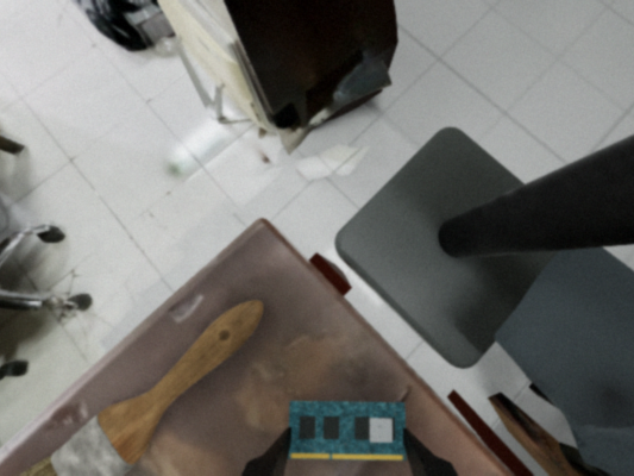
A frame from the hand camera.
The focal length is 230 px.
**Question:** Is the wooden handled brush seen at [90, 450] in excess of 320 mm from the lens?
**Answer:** No

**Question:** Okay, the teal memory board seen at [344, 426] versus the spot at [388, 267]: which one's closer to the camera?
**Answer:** The teal memory board seen at [344, 426], it seems.

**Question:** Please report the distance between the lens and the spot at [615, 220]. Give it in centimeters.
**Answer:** Looks like 22.2 cm.

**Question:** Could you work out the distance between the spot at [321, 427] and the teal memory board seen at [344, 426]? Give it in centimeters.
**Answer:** 1.3 cm

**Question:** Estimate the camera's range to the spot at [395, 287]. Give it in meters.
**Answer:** 0.665 m, roughly.

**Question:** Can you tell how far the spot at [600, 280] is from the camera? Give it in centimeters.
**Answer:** 37.7 cm.

